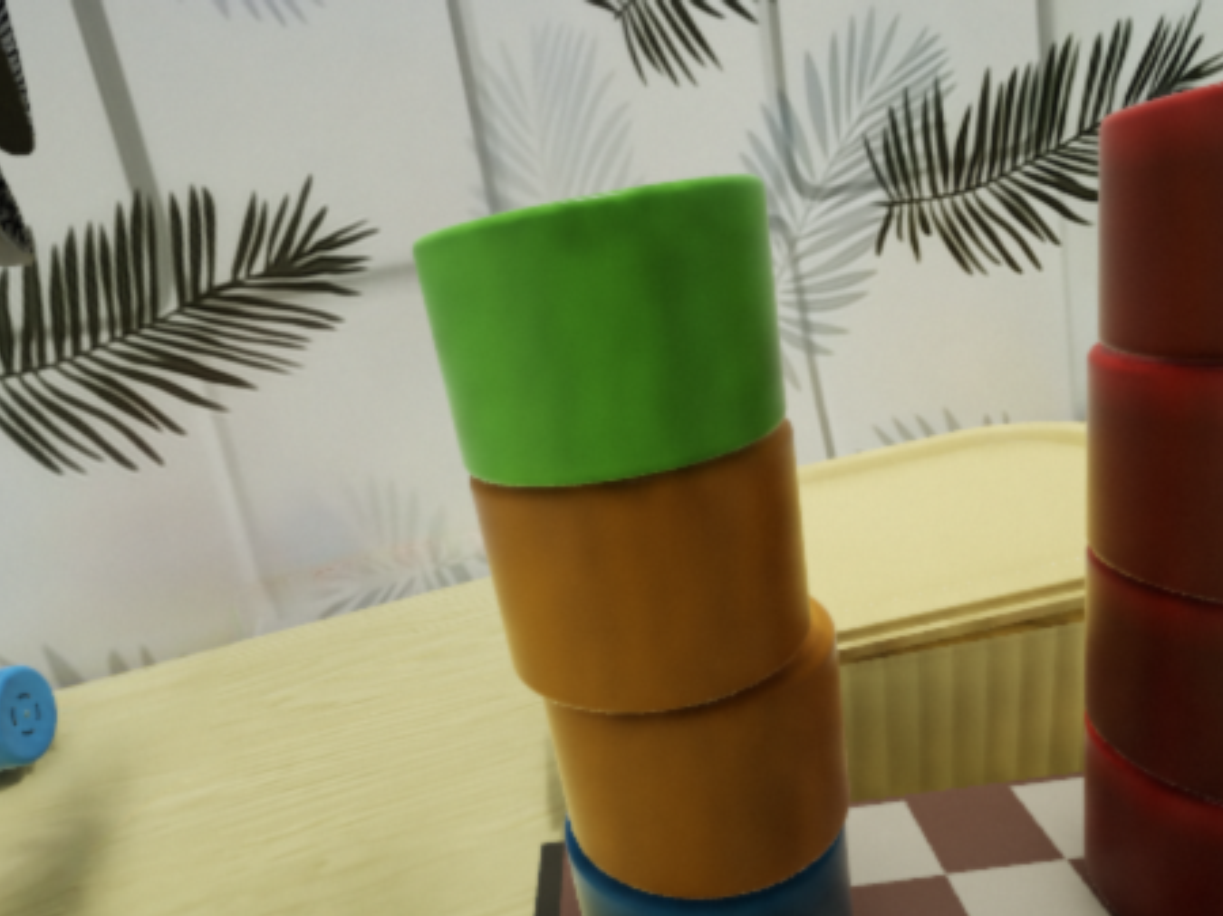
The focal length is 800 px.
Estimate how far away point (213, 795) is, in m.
0.331
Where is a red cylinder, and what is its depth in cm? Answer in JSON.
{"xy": [1175, 852], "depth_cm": 14.1}
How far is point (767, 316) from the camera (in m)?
0.115
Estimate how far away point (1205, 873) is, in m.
0.138
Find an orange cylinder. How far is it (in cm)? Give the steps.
Pixel: (604, 640)
Edge pixels: (497, 606), (803, 550)
Apparent size = √((803 − 497)² + (606 − 550)²) = 311 px
Real size ≈ 4.9 cm
Distance from the camera = focal length × real size ÷ apparent size = 800 × 4.9 ÷ 311 = 12.6 cm
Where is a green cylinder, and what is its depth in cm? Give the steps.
Pixel: (648, 376)
Edge pixels: (440, 366), (777, 305)
Apparent size = √((777 − 440)² + (366 − 305)²) = 342 px
Real size ≈ 4.9 cm
Distance from the camera = focal length × real size ÷ apparent size = 800 × 4.9 ÷ 342 = 11.5 cm
